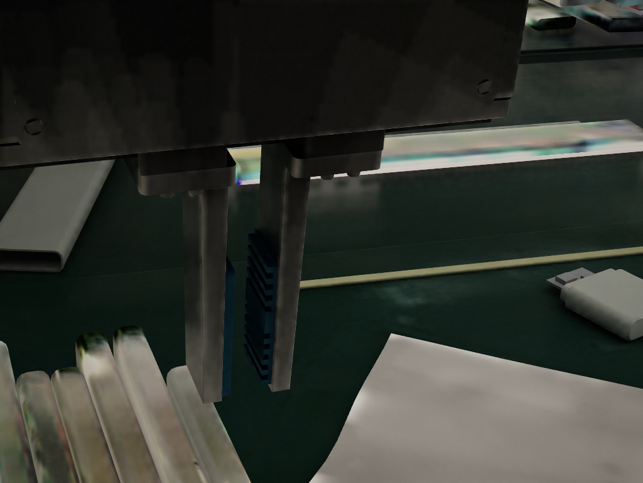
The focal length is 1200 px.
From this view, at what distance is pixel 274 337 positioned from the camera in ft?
1.22

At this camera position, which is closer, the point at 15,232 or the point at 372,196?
the point at 15,232

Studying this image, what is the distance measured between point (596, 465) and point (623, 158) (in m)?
0.36

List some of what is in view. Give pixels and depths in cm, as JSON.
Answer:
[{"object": "long flat bar", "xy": [396, 151], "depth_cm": 74.0}, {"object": "long thin strip", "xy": [366, 278], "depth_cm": 59.8}, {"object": "small white plastic block", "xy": [621, 316], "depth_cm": 55.3}]

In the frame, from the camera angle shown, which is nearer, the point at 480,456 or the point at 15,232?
the point at 480,456

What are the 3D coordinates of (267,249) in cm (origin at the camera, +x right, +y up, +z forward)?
(-1.6, -0.3, 36.2)

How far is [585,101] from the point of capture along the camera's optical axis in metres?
0.88

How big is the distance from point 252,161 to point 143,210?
0.08 metres

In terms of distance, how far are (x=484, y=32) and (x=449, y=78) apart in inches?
0.62

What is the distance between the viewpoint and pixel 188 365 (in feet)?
1.27

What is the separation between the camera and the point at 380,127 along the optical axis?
33.1 centimetres

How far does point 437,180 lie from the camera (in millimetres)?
733

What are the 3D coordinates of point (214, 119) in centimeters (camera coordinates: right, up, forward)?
(-2.8, 3.1, 31.2)

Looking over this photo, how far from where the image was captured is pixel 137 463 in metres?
0.39

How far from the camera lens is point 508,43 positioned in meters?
0.33

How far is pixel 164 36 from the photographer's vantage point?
11.62 inches

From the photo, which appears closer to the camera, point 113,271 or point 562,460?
point 562,460

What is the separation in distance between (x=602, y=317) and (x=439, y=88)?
262 millimetres
